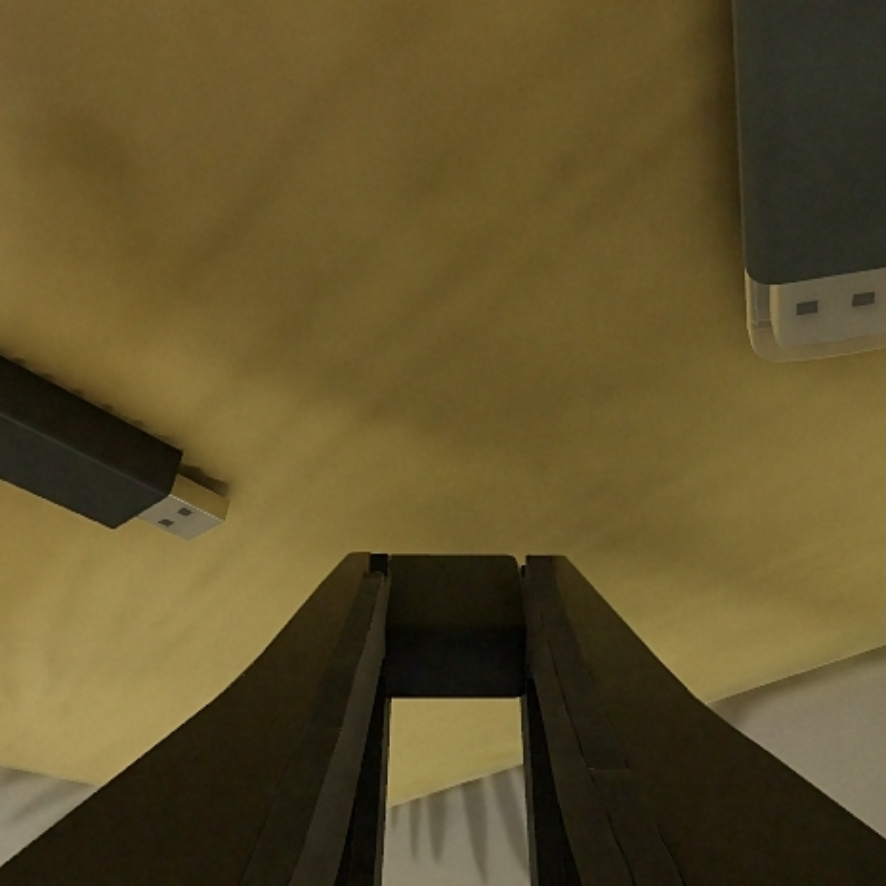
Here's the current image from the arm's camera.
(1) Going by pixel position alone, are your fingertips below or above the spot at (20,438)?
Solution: Below.
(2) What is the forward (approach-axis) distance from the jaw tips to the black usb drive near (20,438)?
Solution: 3.0 centimetres.
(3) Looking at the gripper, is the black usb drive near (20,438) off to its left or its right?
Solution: Left.
